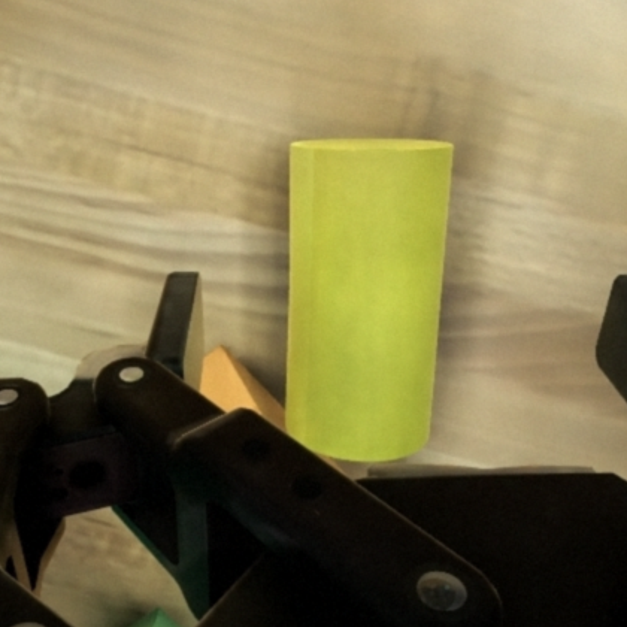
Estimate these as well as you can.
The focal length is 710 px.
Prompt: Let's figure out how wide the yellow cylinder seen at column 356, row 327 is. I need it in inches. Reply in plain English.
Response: Edge to edge, the yellow cylinder seen at column 356, row 327 spans 1.4 in.

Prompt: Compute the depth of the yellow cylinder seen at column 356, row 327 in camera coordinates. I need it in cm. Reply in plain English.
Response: The depth of the yellow cylinder seen at column 356, row 327 is 16.5 cm.

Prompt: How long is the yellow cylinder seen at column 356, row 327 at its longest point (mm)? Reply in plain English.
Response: The overall length of the yellow cylinder seen at column 356, row 327 works out to 76 mm.

